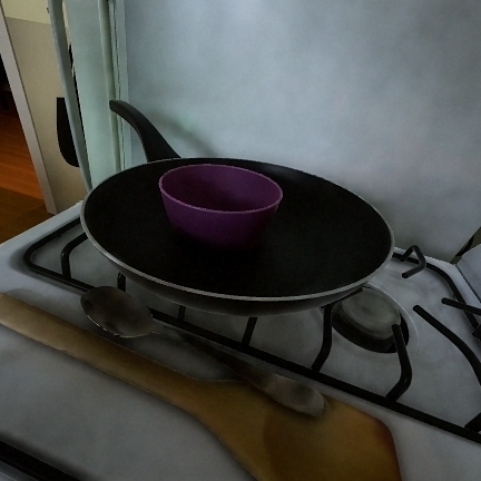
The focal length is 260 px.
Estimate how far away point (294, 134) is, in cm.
42.0
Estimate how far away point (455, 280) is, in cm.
33.9
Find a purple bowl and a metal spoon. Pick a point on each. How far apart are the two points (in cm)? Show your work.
Purple bowl: at (223, 222), depth ≈ 21.3 cm
Metal spoon: at (136, 318), depth ≈ 21.0 cm
Gap in the image plane ≈ 10.5 cm
Depth gap = 21.3 − 21.0 = 0.3 cm
Total distance = √(gap in the image plane² + depth gap²) = √(10.5² + 0.3²) = 10.5 cm
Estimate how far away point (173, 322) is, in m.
0.22
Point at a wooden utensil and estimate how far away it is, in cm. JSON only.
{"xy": [259, 448], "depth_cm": 15.1}
